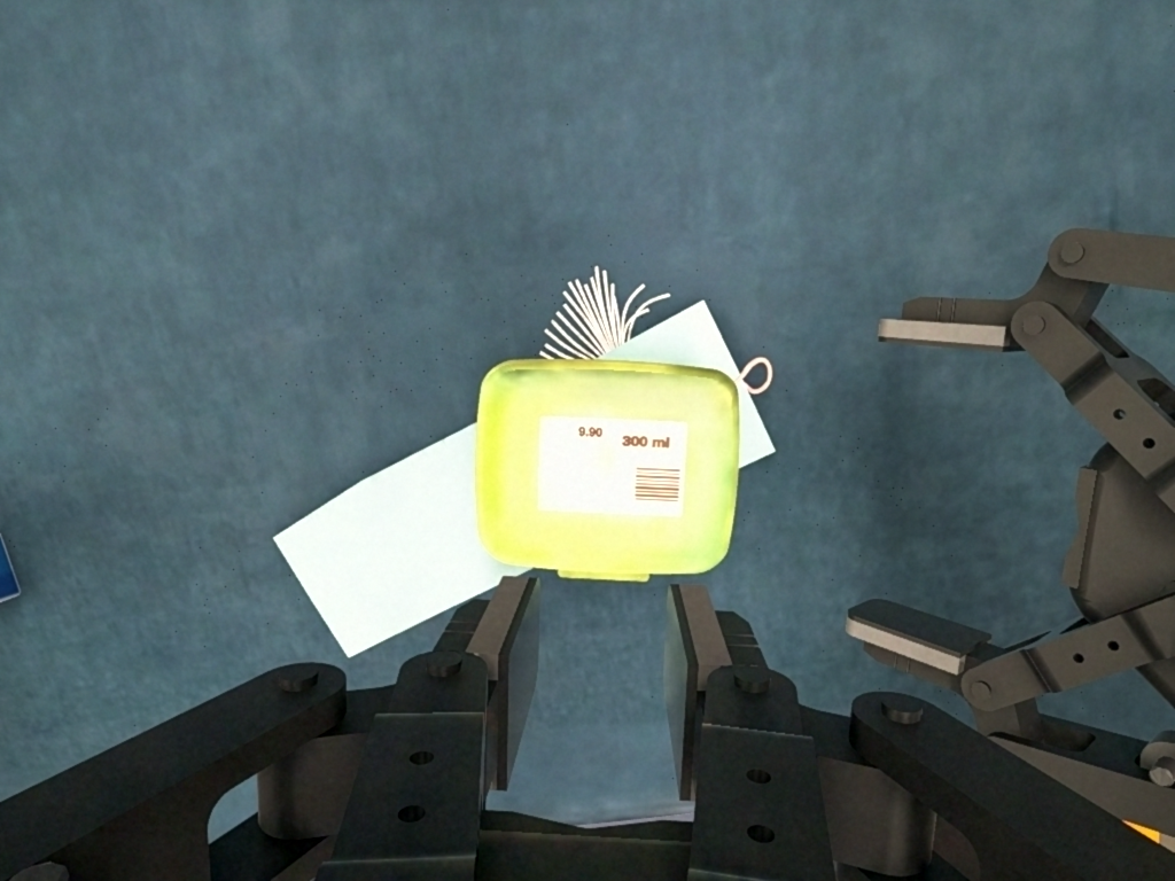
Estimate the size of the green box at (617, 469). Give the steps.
Real size ≈ 8.9 cm
Edges: (475, 463), (737, 475)
Apparent size = √((737 - 475)² + (475 - 463)²) = 262 px
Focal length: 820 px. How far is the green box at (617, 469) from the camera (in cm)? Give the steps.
Distance = focal length × real size / apparent size = 820 × 8.9 / 262 = 27.9 cm
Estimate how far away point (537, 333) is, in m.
0.341
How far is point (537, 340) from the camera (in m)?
0.341
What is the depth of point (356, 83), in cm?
32.8
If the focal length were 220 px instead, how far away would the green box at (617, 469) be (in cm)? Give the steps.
Distance = focal length × real size / apparent size = 220 × 8.9 / 262 = 7.5 cm
